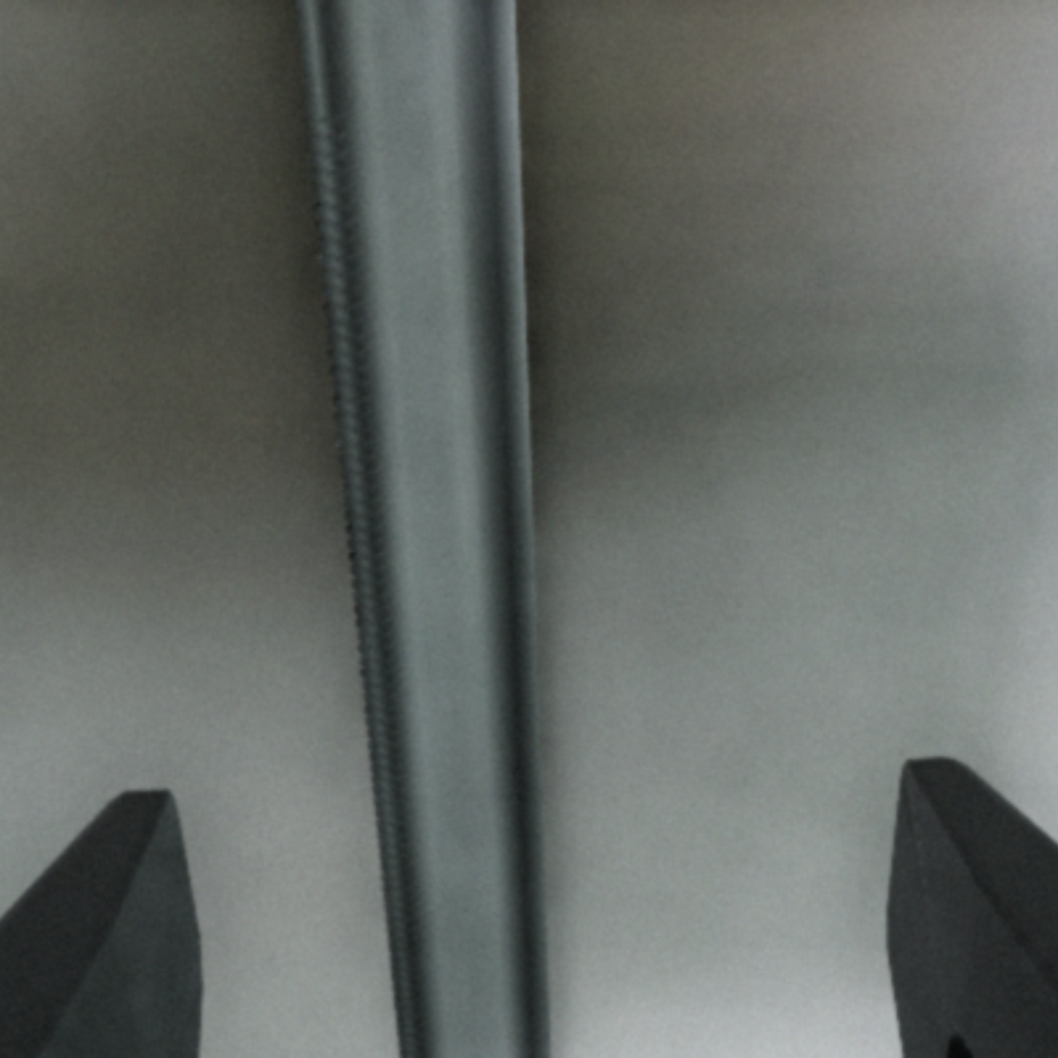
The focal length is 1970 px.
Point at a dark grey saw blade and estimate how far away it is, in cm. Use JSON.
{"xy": [421, 91], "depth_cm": 10.5}
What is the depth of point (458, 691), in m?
0.129
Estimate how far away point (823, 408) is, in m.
0.118
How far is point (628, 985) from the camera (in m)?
0.147
